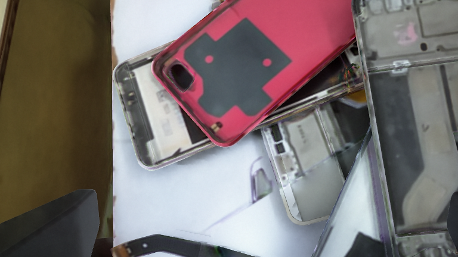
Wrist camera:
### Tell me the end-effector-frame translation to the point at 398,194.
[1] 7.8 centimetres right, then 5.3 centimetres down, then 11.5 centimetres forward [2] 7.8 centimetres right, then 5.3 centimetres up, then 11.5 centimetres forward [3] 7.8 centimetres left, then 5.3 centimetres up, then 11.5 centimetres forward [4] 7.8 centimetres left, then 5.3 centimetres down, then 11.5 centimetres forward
[1] 7.8 centimetres right, then 5.3 centimetres down, then 11.5 centimetres forward

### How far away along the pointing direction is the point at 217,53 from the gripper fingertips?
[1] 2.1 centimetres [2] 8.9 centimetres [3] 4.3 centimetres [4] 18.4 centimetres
[4] 18.4 centimetres

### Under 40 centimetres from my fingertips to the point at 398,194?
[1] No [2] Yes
[2] Yes

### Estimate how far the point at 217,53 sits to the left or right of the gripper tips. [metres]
0.018 metres left.

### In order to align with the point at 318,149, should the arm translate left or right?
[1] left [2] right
[2] right

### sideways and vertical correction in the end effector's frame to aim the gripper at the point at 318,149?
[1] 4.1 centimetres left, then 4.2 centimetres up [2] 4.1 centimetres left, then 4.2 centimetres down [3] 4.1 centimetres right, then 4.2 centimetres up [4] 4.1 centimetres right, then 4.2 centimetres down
[4] 4.1 centimetres right, then 4.2 centimetres down

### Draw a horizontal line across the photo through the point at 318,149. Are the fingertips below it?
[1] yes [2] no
[1] yes

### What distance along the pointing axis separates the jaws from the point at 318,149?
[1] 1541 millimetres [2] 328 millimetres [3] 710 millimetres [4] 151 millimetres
[4] 151 millimetres

